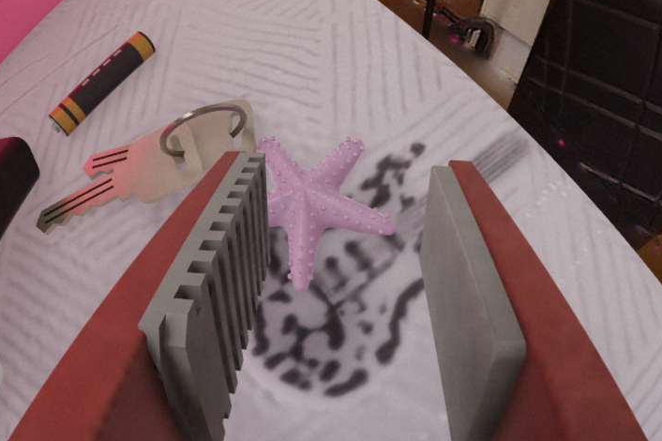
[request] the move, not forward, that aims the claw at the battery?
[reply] Left by 89 millimetres / up by 7 millimetres.
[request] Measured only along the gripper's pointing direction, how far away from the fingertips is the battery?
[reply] 64 millimetres.
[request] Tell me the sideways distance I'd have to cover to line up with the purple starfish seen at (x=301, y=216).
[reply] Left by 12 millimetres.
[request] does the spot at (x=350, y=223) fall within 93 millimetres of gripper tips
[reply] Yes.
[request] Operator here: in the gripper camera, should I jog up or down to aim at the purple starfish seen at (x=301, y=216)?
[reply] Down.
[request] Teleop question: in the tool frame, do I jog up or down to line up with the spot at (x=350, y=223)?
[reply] Down.
